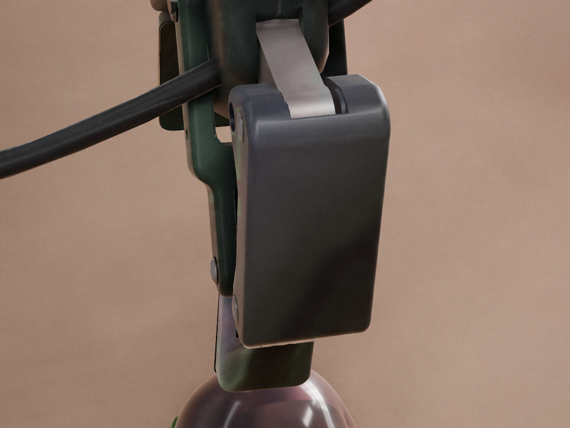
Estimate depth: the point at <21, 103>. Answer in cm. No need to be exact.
65 centimeters
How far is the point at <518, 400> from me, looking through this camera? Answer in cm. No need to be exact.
56 centimeters
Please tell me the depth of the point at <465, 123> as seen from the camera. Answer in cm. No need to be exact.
65 centimeters
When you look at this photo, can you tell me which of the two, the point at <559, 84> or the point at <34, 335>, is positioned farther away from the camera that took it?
the point at <559, 84>
